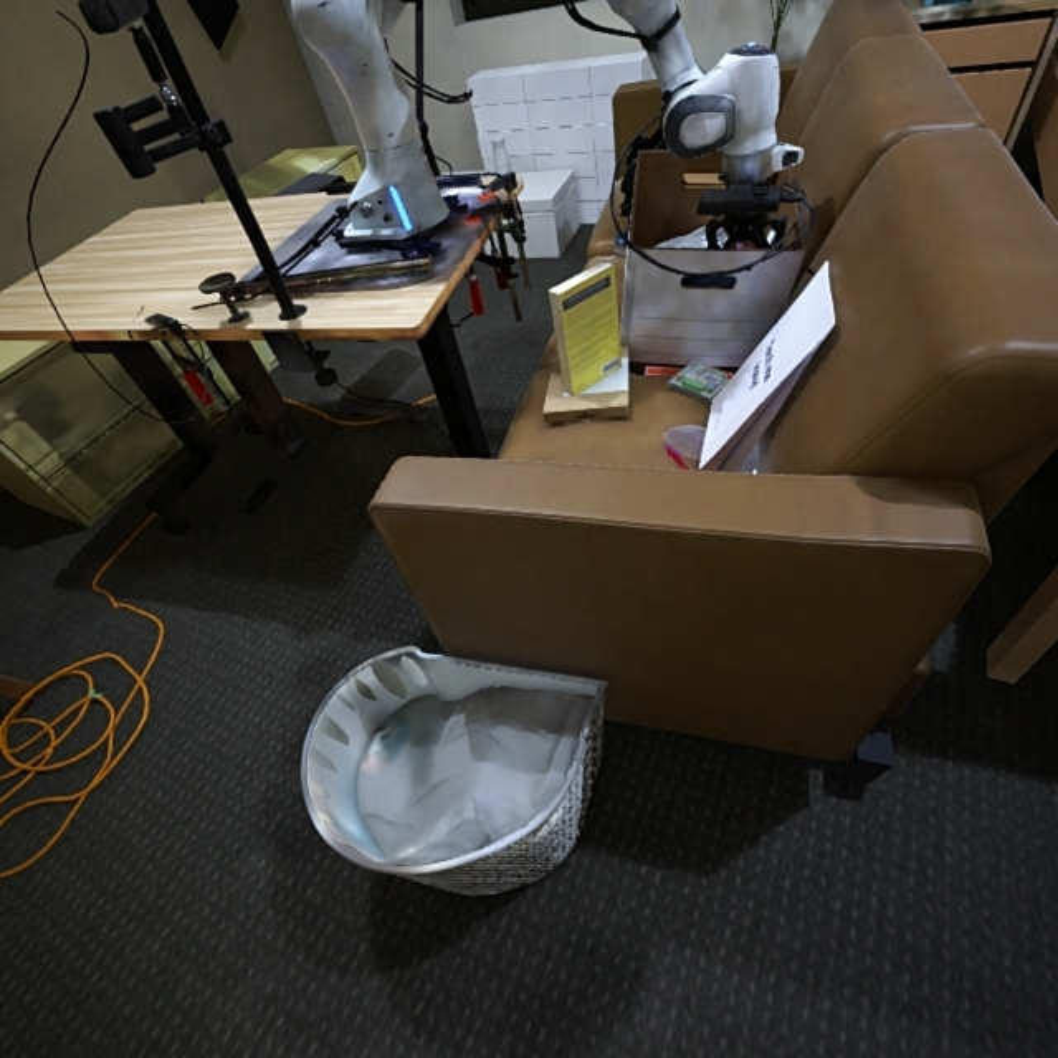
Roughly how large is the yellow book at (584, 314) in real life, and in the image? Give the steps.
Actual size: about 21.1 cm
Edge pixels: (581, 272), (590, 386)
Size in the image = sqrt((590 - 581)^2 + (386 - 272)^2) = 114 px
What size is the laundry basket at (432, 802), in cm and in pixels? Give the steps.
Actual size: about 48.3 cm
Edge pixels: (304, 746), (590, 797)
Size in the image = sqrt((590 - 304)^2 + (797 - 746)^2) = 291 px
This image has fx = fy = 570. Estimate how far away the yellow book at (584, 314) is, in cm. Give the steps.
Depth = focal length * actual size / size in the image = 570 * 21.1 / 114 = 105.5 cm
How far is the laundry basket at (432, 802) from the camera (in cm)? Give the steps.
Depth = focal length * actual size / size in the image = 570 * 48.3 / 291 = 94.6 cm
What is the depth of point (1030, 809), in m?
0.984
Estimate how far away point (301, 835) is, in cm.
116.8
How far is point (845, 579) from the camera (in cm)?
61.0
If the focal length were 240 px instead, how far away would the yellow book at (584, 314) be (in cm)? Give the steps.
Depth = focal length * actual size / size in the image = 240 * 21.1 / 114 = 44.4 cm
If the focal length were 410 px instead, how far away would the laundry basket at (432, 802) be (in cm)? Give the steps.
Depth = focal length * actual size / size in the image = 410 * 48.3 / 291 = 68.1 cm
